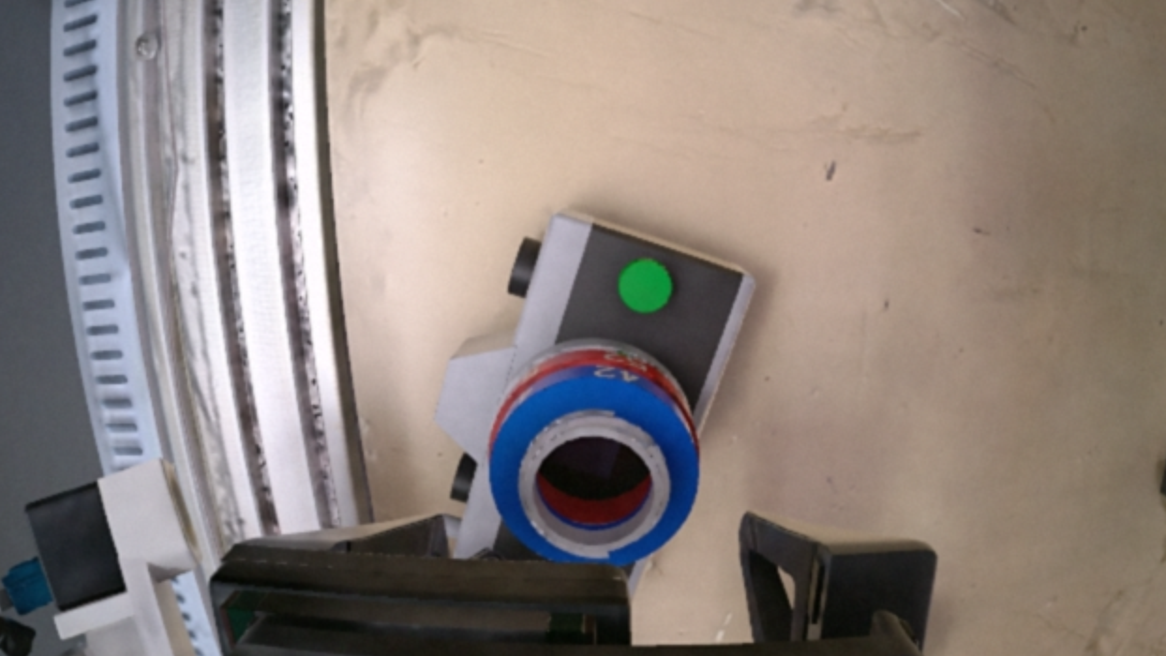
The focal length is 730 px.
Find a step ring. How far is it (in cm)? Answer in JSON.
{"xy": [538, 420], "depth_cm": 20.0}
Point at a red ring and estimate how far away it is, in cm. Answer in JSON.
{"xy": [565, 358], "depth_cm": 21.3}
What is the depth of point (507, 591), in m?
0.105
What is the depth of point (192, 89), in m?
0.235
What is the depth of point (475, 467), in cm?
25.4
